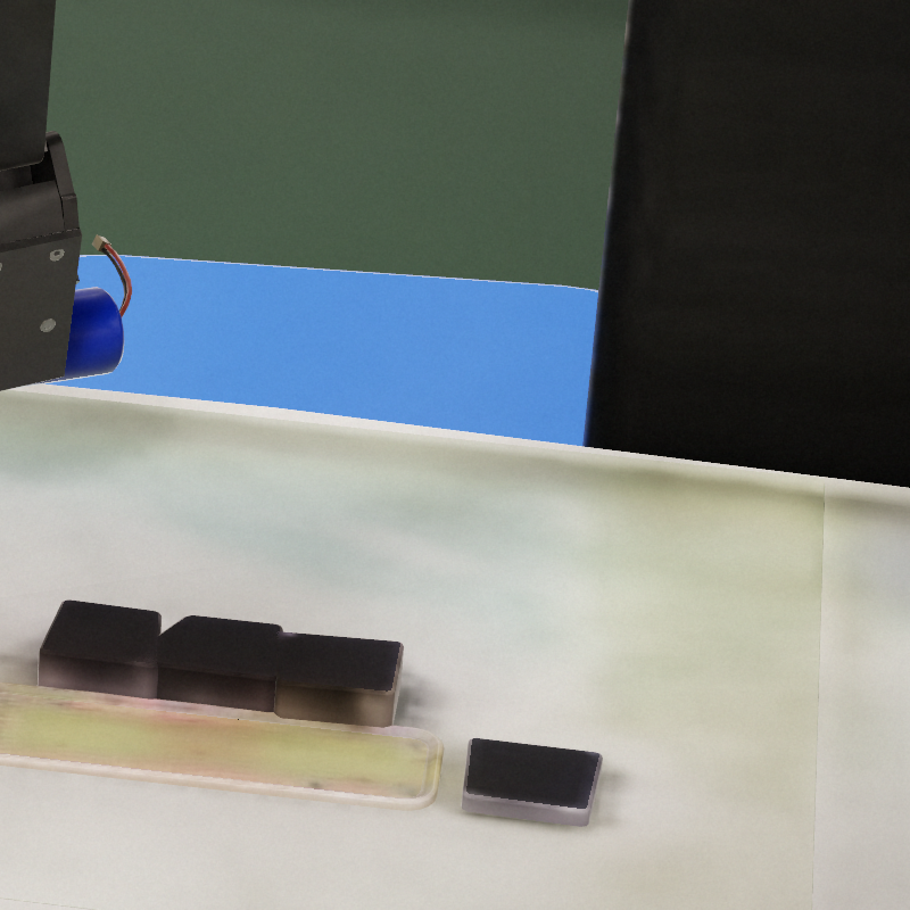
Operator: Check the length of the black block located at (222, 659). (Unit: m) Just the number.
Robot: 0.076
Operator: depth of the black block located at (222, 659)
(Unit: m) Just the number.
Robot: 0.924
